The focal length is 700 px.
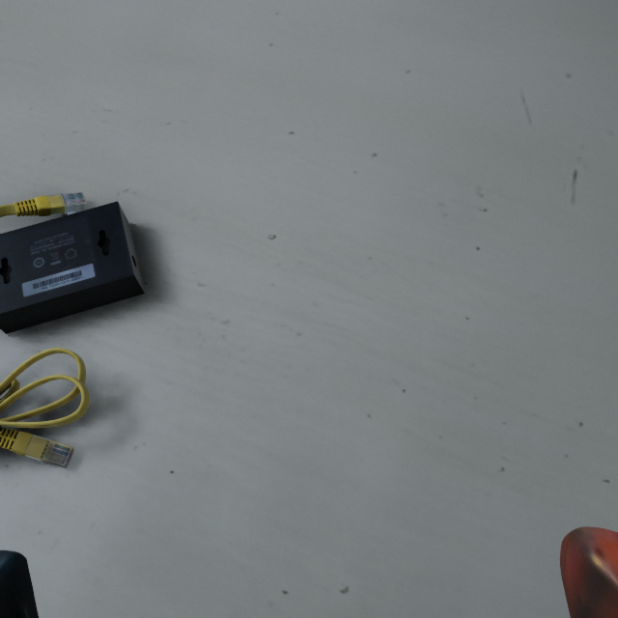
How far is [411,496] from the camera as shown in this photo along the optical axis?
1.152 feet

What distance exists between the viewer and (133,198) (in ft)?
1.44

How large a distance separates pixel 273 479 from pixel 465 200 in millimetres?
202

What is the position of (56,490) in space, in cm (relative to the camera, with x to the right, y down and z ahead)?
(-13.0, 9.3, 36.2)

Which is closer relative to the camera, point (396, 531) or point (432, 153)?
point (396, 531)

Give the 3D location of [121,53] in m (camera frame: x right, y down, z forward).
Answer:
(-0.133, -0.180, 0.495)

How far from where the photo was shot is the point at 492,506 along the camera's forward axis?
0.35 meters

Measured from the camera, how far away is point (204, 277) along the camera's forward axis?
1.353ft

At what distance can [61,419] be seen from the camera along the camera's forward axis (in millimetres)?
353

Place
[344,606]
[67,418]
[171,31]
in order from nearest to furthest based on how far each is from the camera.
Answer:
1. [344,606]
2. [67,418]
3. [171,31]

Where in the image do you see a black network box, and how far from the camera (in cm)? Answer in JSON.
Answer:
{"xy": [94, 246], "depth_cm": 39.9}

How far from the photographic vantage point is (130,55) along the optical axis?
49.4 centimetres

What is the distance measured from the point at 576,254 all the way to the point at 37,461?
1.052ft

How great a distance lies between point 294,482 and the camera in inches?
14.07

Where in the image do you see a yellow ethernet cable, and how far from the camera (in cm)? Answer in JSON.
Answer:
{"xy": [66, 420], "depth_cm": 35.4}

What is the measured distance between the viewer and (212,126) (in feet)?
1.51

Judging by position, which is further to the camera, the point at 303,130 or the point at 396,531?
the point at 303,130

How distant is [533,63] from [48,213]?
33.0 cm

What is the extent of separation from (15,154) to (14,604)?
0.40m
